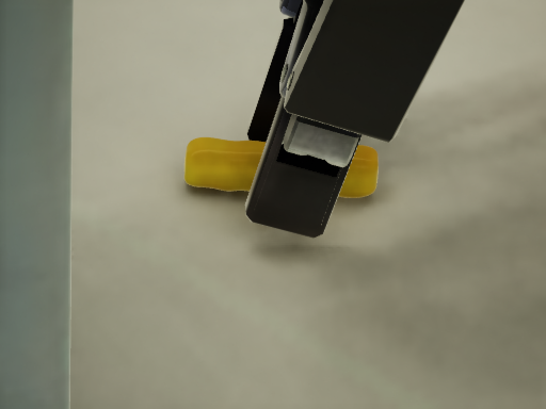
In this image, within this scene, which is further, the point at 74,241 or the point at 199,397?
the point at 74,241

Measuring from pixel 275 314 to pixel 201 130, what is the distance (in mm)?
93

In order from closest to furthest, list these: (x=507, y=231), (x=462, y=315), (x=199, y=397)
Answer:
(x=199, y=397) < (x=462, y=315) < (x=507, y=231)

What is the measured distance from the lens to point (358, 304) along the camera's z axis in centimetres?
42.3

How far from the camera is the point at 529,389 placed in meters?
0.397

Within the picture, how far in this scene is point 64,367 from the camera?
294 mm

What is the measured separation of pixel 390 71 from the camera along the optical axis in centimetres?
37.7

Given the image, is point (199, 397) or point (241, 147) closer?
point (199, 397)

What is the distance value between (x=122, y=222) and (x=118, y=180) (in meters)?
0.021

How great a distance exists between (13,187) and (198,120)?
23.0 centimetres

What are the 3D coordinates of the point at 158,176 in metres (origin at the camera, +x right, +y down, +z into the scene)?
(-0.032, -0.008, 0.470)

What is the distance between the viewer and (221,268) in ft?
1.419

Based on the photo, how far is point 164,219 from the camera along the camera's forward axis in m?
0.451

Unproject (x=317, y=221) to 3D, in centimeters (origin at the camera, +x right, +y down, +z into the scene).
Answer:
(1.1, 0.4, 43.4)

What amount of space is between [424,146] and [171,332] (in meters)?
0.119

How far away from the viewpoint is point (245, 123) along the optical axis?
0.498 meters

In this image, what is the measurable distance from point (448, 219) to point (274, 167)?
60 millimetres

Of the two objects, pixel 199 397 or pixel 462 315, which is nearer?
pixel 199 397

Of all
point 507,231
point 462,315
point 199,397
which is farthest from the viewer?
point 507,231

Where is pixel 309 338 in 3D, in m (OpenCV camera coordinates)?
(0.009, 0.033, 0.409)

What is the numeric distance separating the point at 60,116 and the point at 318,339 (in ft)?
0.515

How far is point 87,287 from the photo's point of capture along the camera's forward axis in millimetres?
423

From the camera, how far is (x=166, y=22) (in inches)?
21.73
